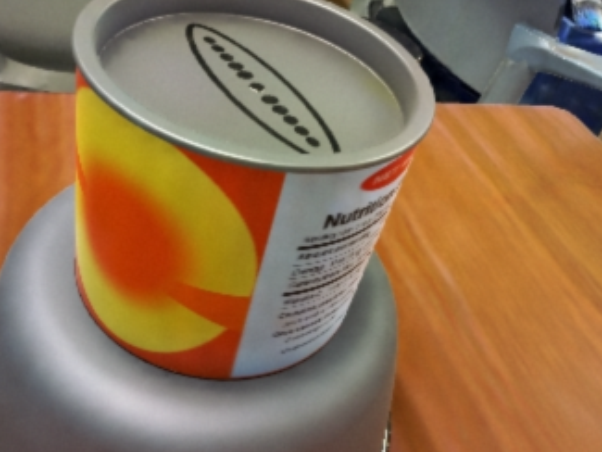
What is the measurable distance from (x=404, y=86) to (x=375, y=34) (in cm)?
1.5

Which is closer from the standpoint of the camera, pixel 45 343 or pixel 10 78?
pixel 45 343

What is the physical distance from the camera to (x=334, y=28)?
5.39 inches

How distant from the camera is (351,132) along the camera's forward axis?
0.376ft

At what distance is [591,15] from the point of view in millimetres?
843

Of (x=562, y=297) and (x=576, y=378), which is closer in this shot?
(x=576, y=378)

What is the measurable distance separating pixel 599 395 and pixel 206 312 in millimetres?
162

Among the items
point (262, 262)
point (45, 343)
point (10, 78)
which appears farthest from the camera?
point (10, 78)

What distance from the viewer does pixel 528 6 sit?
2.376 ft

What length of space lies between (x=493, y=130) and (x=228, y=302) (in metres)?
0.26

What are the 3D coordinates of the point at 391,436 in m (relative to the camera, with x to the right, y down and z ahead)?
(0.026, 0.061, 0.187)

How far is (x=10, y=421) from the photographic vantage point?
13.2 cm

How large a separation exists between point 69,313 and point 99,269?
0.73 inches

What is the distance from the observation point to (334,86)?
126 mm

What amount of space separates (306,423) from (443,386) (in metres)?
0.09

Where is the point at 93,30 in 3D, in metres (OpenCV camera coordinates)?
(-0.035, -0.033, 0.106)

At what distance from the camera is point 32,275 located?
138 mm

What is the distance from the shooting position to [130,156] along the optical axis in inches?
3.82

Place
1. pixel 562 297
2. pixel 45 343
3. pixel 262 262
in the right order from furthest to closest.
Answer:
1. pixel 562 297
2. pixel 45 343
3. pixel 262 262

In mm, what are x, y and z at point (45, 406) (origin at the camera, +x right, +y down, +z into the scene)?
(-49, 34, 124)

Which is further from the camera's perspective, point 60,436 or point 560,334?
point 560,334

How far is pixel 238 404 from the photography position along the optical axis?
12.6 cm

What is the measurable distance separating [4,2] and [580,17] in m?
0.76
